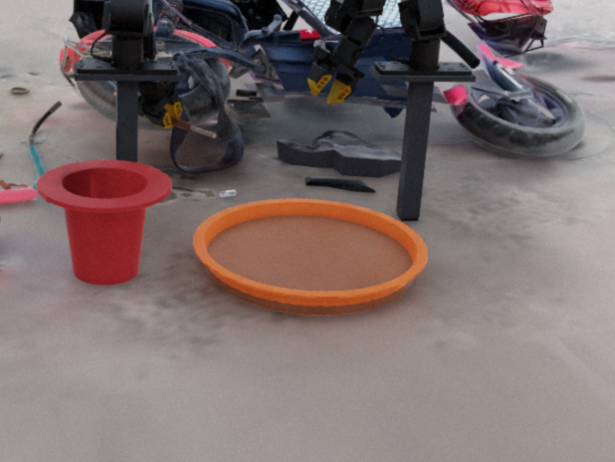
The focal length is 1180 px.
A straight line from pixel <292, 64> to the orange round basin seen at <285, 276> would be 2.8 feet long.
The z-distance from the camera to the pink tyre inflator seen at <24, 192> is 8.4 feet.
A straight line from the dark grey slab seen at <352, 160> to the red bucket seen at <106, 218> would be 2.7 feet long.
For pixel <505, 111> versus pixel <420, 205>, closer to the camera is pixel <420, 205>.
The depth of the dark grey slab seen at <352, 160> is 9.3 feet.
